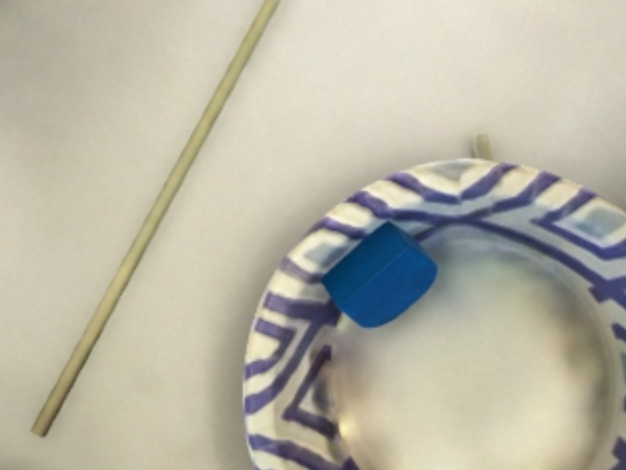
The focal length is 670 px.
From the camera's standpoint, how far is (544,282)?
0.794ft

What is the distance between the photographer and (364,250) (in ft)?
0.727

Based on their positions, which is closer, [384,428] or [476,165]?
[476,165]

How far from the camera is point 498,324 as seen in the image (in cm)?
24.6

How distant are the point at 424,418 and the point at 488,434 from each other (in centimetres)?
2.4

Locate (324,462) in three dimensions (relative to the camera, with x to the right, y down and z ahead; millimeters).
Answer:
(5, 78, 238)

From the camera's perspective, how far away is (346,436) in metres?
0.251

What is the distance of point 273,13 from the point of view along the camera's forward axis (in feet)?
0.796

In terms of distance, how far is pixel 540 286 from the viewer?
0.243 metres

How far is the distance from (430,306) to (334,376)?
0.044m

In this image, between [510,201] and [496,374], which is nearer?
[510,201]

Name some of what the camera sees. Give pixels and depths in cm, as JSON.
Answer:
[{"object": "stick", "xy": [37, 428], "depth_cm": 24.1}]

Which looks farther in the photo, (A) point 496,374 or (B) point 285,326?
(A) point 496,374

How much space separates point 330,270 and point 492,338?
0.225ft

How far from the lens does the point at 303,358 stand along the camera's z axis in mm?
236

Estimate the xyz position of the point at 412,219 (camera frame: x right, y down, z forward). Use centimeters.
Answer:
(3.4, -0.6, 22.6)

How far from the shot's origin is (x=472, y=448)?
24.9 centimetres

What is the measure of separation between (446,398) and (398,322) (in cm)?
3.2
